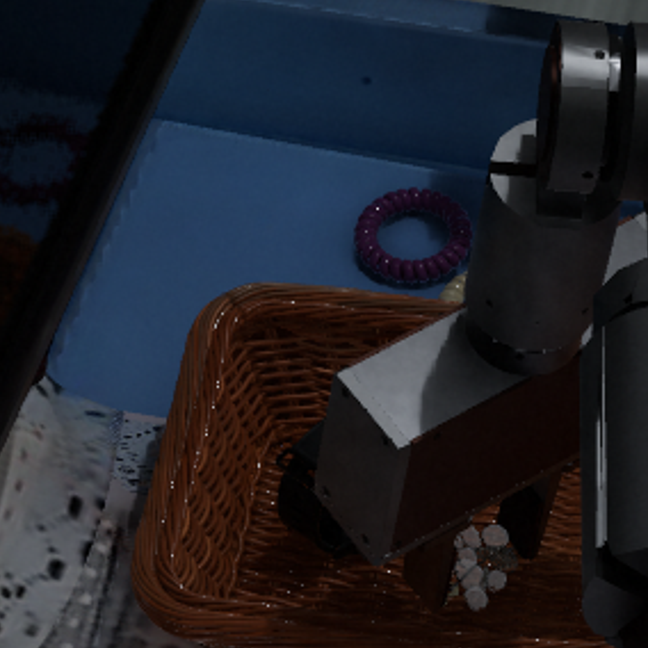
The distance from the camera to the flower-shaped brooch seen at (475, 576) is 2.27 meters.
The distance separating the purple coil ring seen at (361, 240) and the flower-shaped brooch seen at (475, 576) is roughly 0.23 meters.
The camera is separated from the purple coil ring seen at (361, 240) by 2.44 meters.
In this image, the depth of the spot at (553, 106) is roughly 2.01 meters.
